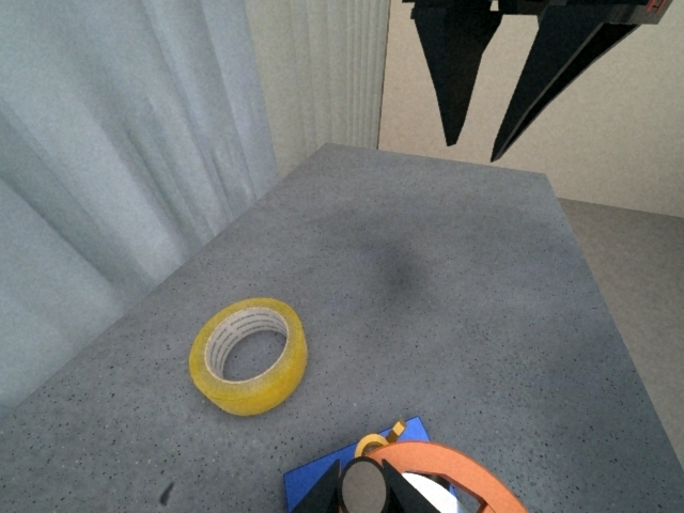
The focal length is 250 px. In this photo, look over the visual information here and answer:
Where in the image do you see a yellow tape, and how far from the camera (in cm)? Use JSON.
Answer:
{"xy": [230, 398], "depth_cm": 21.5}

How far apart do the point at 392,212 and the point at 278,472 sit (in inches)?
16.50

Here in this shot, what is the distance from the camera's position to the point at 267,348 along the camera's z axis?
29.5 centimetres

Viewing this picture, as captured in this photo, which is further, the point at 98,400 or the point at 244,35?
the point at 244,35

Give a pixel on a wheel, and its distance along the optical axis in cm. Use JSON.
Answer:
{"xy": [359, 495], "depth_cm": 7.4}

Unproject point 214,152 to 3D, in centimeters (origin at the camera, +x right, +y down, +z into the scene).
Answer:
(-21.9, -18.0, 44.2)

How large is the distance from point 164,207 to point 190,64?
0.207 meters

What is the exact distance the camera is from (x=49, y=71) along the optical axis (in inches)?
9.59

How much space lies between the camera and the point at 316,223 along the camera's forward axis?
1.537ft

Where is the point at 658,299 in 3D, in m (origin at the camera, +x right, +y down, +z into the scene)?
(1.613, 0.219, 1.210)

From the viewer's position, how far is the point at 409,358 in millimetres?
282

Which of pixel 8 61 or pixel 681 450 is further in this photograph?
pixel 681 450

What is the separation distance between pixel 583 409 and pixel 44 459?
499mm

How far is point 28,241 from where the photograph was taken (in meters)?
0.257

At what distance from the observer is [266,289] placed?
1.178 ft

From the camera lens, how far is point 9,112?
0.777ft

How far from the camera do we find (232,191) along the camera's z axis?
50.1 cm

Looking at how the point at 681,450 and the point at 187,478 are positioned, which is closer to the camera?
the point at 187,478

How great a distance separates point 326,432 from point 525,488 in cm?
17.2
